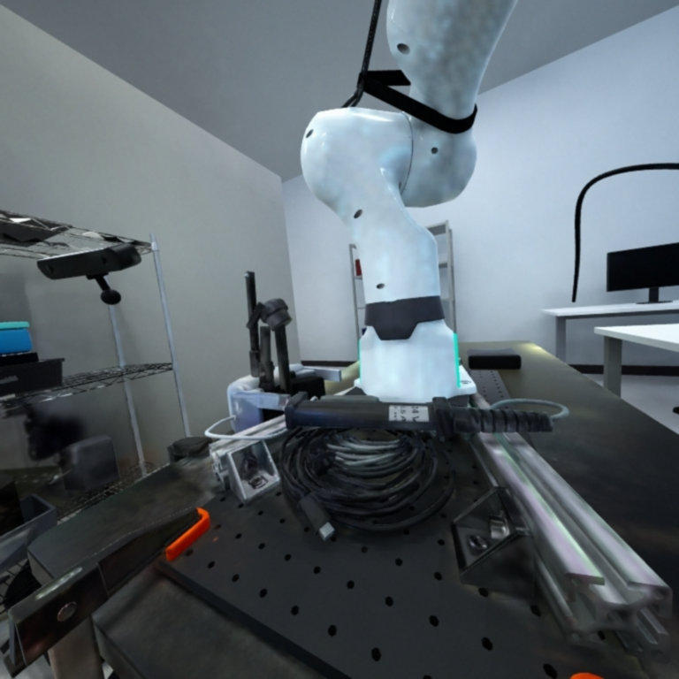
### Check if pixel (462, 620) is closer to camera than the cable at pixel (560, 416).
yep

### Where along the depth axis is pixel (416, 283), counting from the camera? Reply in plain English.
Roughly 13 inches from the viewpoint.

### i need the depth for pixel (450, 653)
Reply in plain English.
5 inches.

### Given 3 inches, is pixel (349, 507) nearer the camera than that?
nope

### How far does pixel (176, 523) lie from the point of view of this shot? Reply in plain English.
It's 8 inches away.

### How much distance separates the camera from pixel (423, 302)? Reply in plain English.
About 13 inches.

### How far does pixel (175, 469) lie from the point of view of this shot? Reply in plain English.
13 inches.

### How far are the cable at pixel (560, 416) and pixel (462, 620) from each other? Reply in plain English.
Around 7 inches, point to point.

